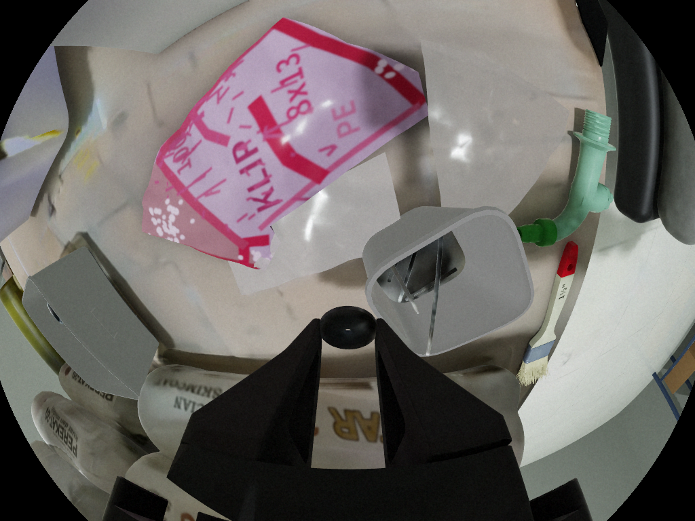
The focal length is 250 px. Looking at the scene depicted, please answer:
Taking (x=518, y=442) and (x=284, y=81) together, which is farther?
(x=518, y=442)

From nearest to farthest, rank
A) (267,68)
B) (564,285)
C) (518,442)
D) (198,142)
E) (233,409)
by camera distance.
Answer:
(233,409) < (267,68) < (198,142) < (518,442) < (564,285)

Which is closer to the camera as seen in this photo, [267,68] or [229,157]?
[267,68]

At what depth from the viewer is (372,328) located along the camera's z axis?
0.362 ft

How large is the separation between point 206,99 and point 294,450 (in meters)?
0.163

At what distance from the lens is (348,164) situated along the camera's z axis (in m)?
0.127

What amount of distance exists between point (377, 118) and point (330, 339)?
0.111 m

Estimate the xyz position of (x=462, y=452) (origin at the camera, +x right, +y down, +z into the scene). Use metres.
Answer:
(0.022, 0.038, 0.036)

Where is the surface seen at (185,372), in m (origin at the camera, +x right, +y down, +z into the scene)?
(-0.179, 0.123, 0.221)

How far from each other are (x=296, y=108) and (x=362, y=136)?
3.6 centimetres

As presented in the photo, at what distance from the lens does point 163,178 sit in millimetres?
128

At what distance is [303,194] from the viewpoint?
135 millimetres

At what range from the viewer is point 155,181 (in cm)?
13.1

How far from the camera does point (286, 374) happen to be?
0.208 feet

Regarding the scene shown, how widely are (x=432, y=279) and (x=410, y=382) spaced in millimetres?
126

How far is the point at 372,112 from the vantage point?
0.362ft

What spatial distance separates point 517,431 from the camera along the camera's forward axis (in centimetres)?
14.9

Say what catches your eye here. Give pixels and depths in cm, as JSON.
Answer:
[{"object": "black oval disc", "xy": [358, 327], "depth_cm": 11.0}, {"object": "light green plastic tap", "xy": [566, 223], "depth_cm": 13.2}, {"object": "metal pin", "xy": [436, 302], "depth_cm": 14.8}, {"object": "paintbrush", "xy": [539, 346], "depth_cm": 21.1}, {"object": "grey box", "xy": [97, 337], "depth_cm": 15.6}]
